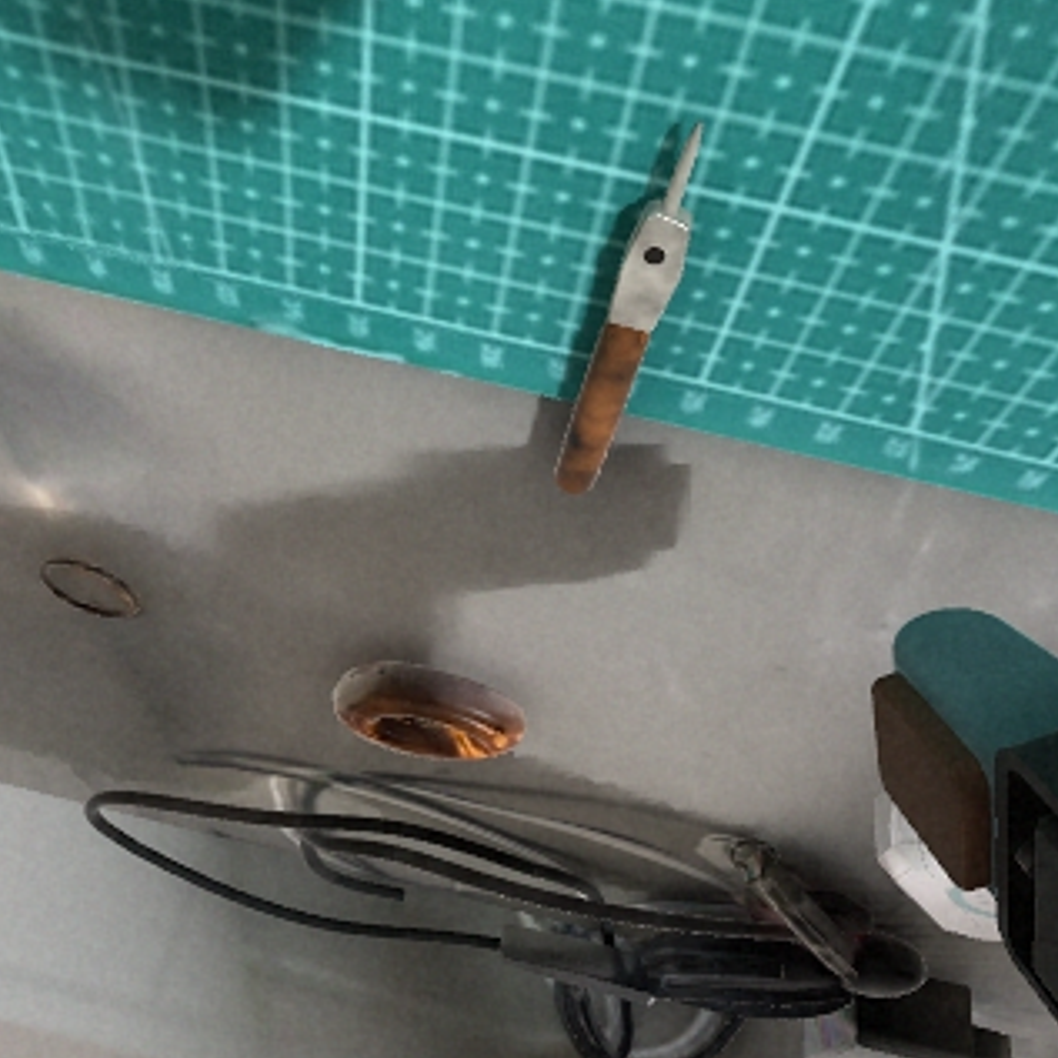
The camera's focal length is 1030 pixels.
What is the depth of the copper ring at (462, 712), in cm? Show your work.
True size: about 4.5 cm
Opposite edges: (334, 689), (523, 737)
Size in pixels = sqrt((523 - 334)^2 + (737 - 689)^2) = 195 px
Depth = focal length * true size / size in pixels = 1030 * 4.5 / 195 = 23.8 cm
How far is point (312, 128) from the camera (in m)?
0.12
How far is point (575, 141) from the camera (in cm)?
11.7
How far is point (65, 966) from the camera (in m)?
0.39
